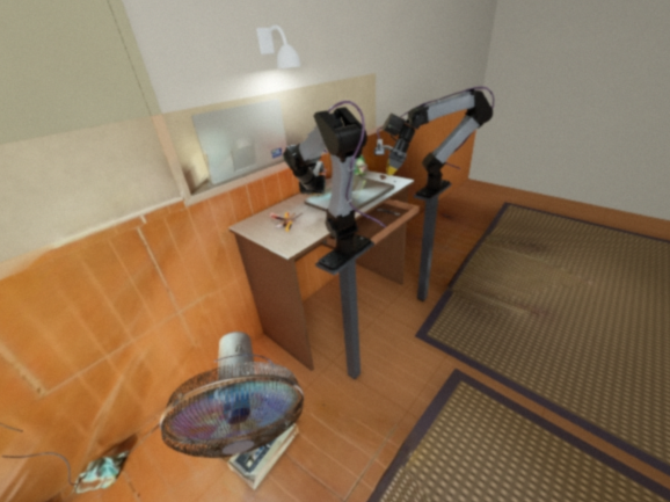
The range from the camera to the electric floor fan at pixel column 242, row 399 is 0.83 meters.
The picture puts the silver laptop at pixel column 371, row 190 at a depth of 1.39 meters.
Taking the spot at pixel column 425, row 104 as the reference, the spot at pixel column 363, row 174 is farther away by 0.40 meters.
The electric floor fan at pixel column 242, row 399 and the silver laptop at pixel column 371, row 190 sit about 0.96 meters from each other.
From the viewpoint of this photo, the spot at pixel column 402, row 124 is 1.21 meters away.
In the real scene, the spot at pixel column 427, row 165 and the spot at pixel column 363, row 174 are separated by 0.40 meters, point to point.
